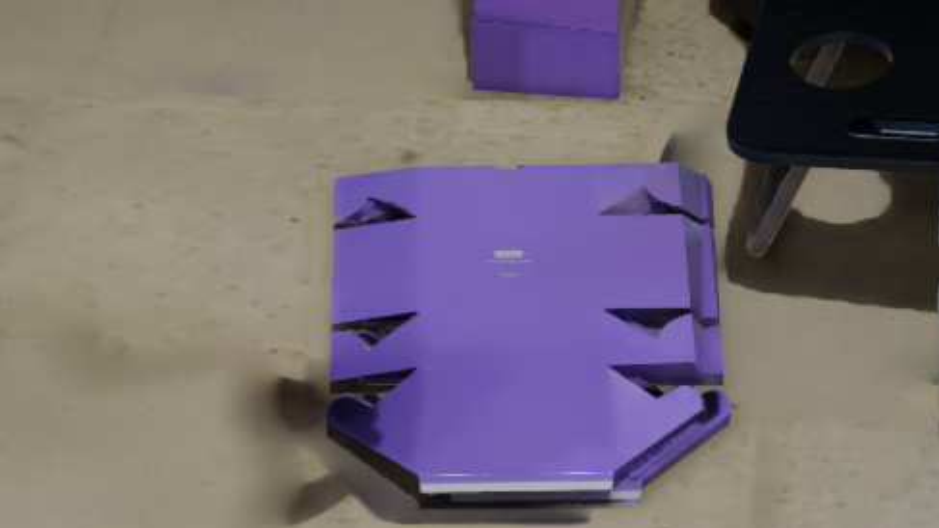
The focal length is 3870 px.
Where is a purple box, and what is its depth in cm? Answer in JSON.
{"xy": [560, 74], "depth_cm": 361.5}
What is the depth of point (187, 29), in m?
3.705
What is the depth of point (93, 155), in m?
3.547
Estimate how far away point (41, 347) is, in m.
3.331
